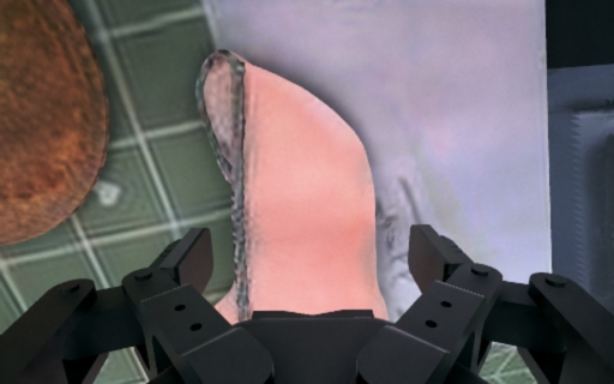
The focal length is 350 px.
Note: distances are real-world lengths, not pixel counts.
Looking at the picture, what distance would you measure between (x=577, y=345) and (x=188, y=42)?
17.6 cm

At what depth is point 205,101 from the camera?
0.163m

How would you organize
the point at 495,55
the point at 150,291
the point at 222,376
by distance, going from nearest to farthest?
the point at 222,376
the point at 150,291
the point at 495,55

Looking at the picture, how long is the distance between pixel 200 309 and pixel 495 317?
0.269 ft

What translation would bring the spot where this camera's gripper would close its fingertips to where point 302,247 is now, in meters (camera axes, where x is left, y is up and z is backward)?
(0.004, -0.006, -0.019)

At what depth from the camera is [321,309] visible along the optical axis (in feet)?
0.607

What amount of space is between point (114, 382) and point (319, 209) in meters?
0.175

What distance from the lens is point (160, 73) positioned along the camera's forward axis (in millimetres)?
165

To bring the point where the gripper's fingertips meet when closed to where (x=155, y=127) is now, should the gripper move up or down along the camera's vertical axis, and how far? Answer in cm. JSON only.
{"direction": "up", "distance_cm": 5.4}

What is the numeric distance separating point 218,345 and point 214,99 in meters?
0.124

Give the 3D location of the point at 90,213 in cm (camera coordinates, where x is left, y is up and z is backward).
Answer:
(11.5, -1.1, -18.4)

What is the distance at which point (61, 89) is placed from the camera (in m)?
0.161

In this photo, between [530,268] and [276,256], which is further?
[530,268]

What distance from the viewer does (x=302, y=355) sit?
73 mm

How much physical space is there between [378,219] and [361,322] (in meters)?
0.108

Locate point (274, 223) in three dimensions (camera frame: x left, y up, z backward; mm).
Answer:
(16, -16, -171)

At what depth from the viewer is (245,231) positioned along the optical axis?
17.2 centimetres

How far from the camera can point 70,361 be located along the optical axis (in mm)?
97

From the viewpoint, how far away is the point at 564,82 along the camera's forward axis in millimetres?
475

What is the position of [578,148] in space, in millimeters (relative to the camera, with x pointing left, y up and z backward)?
(-266, 43, -339)

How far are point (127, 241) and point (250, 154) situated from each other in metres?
0.089

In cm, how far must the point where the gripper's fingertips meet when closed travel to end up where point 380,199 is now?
5.1

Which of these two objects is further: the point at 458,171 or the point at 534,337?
the point at 458,171

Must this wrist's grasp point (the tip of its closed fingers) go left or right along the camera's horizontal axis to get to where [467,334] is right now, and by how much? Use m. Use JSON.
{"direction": "right", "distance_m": 0.033}

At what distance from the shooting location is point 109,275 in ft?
0.640

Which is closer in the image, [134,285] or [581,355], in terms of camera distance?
[581,355]

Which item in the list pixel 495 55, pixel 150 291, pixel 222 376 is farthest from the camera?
pixel 495 55
